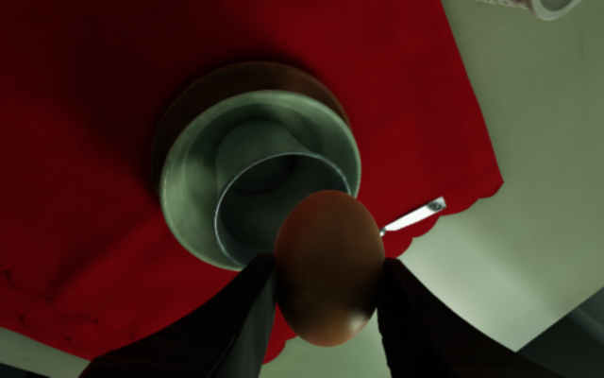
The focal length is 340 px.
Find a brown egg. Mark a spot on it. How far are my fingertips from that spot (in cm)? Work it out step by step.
Where the fingertips would meet: pixel (327, 279), depth ≈ 12.4 cm
Brown egg: pixel (342, 239), depth ≈ 10.6 cm
Ahead = object depth - fingertip depth = 10.6 - 12.4 = -1.8 cm
Right of the fingertips ≈ 0.3 cm
Down from the fingertips ≈ -1.7 cm
Straight-line distance = √(ahead² + right² + down²) = √((-1.8)² + 0.3² + (-1.7)²) = 2.5 cm
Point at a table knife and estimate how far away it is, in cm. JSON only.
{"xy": [438, 204], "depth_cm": 34.7}
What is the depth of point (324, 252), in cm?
10.5
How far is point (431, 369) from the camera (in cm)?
7.0
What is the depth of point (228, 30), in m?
0.213
